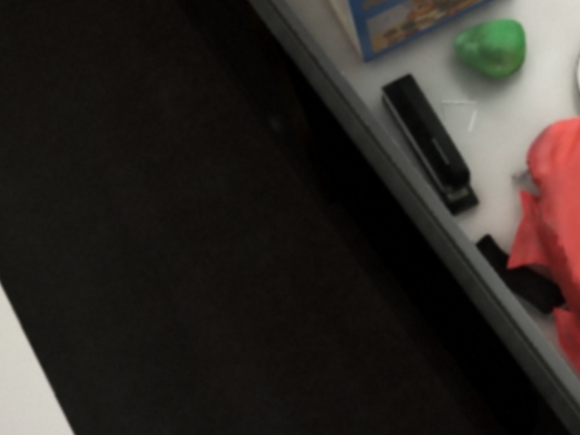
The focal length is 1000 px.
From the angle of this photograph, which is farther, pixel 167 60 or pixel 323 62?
pixel 167 60

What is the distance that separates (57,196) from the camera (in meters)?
2.20

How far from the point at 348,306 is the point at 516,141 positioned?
928mm

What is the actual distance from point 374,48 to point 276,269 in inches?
37.20

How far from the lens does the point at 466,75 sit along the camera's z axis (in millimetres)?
1136

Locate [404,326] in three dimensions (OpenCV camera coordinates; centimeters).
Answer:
(22.2, 21.1, 194.0)

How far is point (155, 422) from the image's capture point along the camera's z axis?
1969 millimetres

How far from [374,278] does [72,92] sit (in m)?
0.85

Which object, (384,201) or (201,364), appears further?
(201,364)

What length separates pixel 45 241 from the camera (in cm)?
216.8

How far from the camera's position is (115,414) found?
1992 mm

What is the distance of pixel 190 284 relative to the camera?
2.06m

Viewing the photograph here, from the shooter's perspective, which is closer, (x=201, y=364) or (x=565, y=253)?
(x=565, y=253)

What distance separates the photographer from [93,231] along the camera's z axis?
2.15 meters

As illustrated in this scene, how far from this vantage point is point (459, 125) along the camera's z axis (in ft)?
3.66

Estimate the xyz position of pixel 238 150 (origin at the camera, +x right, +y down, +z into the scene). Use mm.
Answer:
(-112, -146, 2154)

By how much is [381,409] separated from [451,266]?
0.91m
